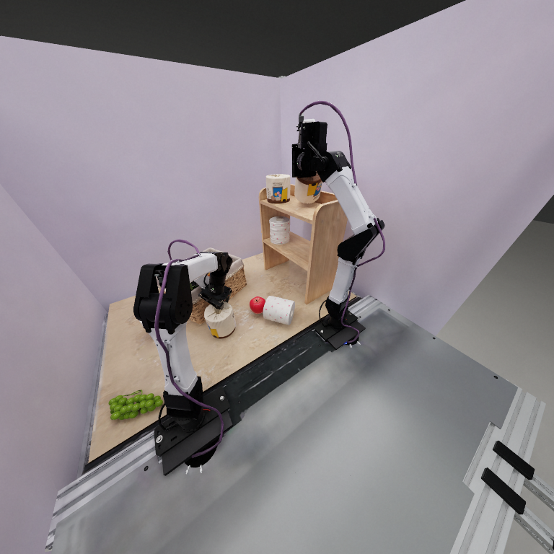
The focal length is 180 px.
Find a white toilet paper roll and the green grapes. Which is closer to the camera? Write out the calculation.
White toilet paper roll: pixel (280, 307), depth ≈ 76.9 cm
Green grapes: pixel (119, 411), depth ≈ 53.8 cm
Depths: 53.8 < 76.9
Closer: green grapes
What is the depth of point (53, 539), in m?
0.383
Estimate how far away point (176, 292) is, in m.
0.365
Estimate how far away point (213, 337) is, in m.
0.776
